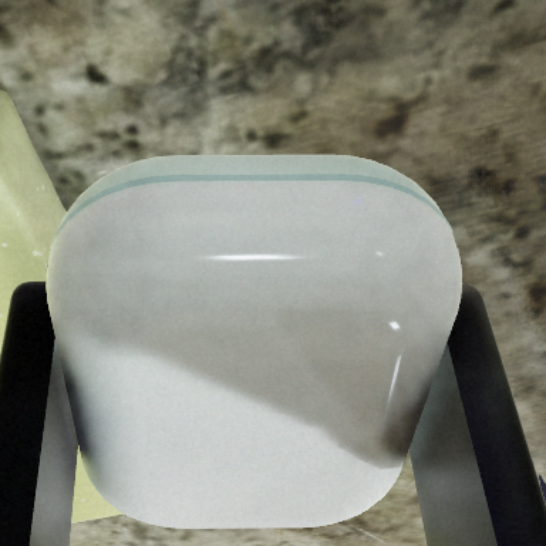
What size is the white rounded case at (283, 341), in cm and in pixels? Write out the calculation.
Actual size: about 4.0 cm
Edges: (57, 341), (446, 341)
Size in the image = 446 - 57 = 389 px
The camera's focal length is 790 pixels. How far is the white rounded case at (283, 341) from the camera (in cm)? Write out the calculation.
Distance from the camera = focal length * actual size / size in the image = 790 * 4.0 / 389 = 8.1 cm
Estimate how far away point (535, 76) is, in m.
0.14
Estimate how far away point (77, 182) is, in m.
0.15
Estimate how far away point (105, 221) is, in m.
0.08
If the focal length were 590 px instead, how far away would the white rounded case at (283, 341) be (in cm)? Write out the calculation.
Distance from the camera = focal length * actual size / size in the image = 590 * 4.0 / 389 = 6.1 cm
